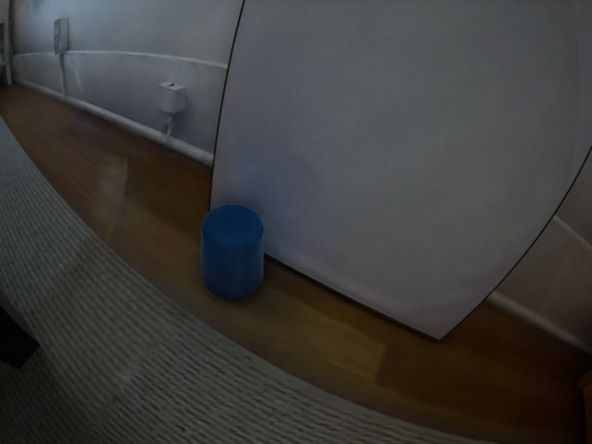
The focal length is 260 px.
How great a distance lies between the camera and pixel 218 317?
26.2cm

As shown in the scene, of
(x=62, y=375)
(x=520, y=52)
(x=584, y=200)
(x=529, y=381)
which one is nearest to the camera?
(x=520, y=52)

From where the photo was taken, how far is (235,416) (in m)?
0.187

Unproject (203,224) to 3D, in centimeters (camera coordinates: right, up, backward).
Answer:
(-8.8, -0.3, -23.9)

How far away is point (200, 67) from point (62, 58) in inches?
27.54

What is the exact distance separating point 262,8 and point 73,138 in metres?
0.573

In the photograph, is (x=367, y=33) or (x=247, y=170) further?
(x=247, y=170)

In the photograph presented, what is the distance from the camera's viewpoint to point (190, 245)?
321mm

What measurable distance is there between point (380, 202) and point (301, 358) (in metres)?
0.175

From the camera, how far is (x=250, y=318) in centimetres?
26.9

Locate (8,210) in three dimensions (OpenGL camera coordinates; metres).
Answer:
(-0.513, 0.020, -0.262)

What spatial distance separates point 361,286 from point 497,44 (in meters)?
0.271

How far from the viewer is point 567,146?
126 mm

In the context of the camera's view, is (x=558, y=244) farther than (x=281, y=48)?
Yes

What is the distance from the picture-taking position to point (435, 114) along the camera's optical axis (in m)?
0.173

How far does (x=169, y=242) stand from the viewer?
1.040ft

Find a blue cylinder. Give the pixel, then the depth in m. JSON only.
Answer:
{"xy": [241, 225], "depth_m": 0.248}

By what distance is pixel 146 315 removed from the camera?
236mm
